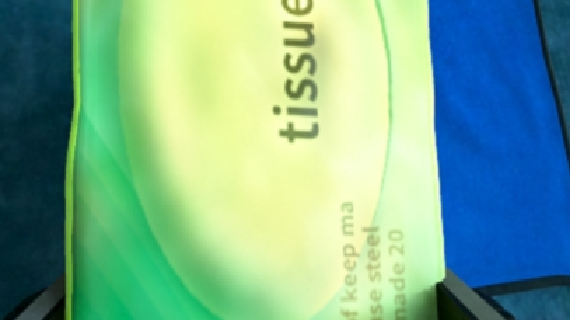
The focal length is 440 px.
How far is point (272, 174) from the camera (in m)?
0.095
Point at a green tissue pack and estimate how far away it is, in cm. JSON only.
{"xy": [294, 171], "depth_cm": 9.6}
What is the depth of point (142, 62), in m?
0.096
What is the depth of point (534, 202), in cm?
31.4
